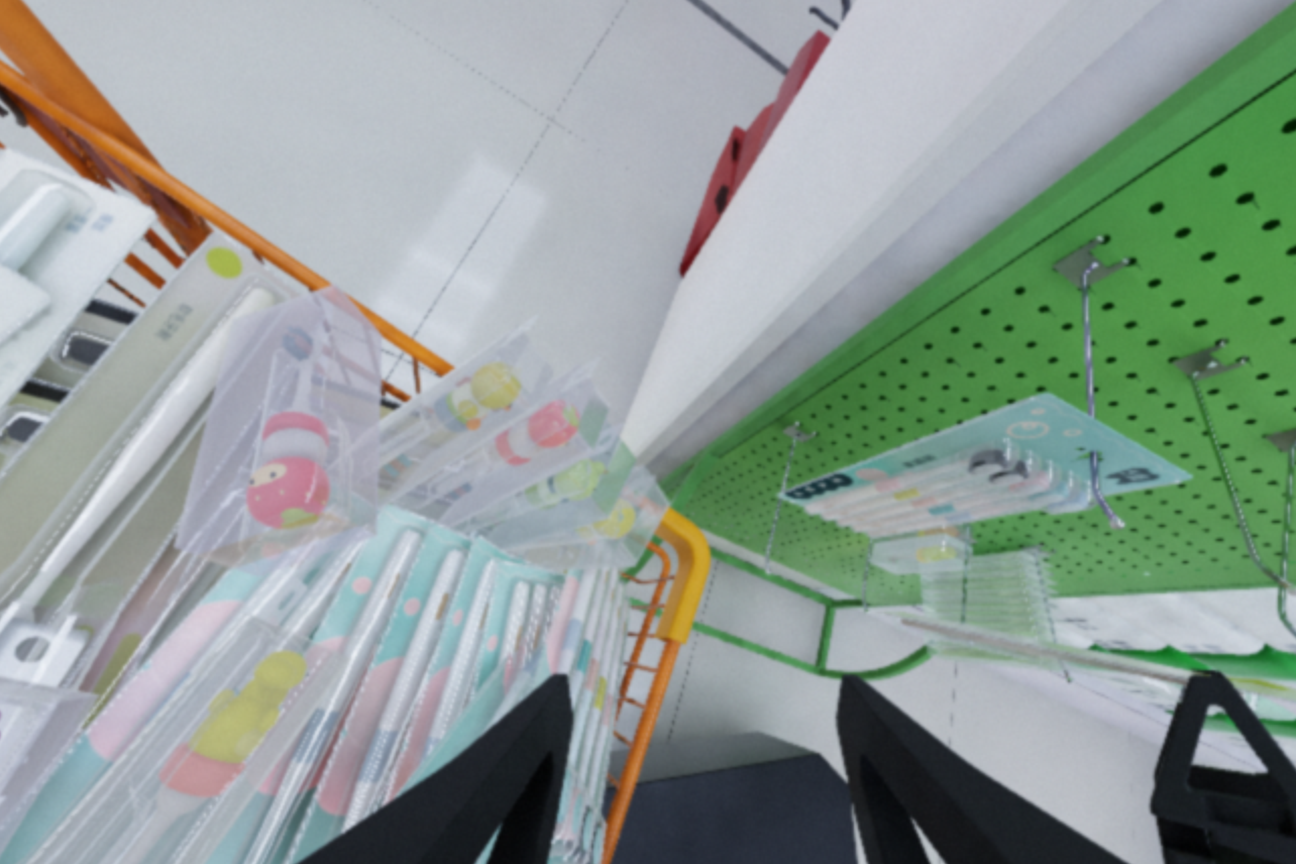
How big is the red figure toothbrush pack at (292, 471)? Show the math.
Actual span ≈ 13.0 cm
Endpoints: (266, 573), (340, 288)
Apparent span = √((340 - 266)² + (573 - 288)²) = 294 px
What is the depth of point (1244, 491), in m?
0.445
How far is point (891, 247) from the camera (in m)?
0.361
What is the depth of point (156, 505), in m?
0.222
